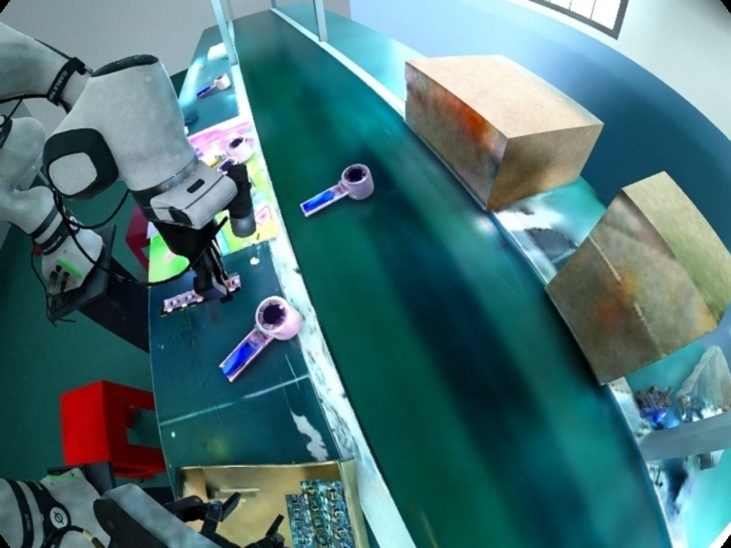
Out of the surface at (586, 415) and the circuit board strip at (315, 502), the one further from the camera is the surface at (586, 415).
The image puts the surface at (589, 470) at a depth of 33.4 cm.
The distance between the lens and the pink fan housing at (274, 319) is 44.6 cm.
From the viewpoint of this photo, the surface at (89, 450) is 57.5 cm away.
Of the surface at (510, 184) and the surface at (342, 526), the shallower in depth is the surface at (342, 526).
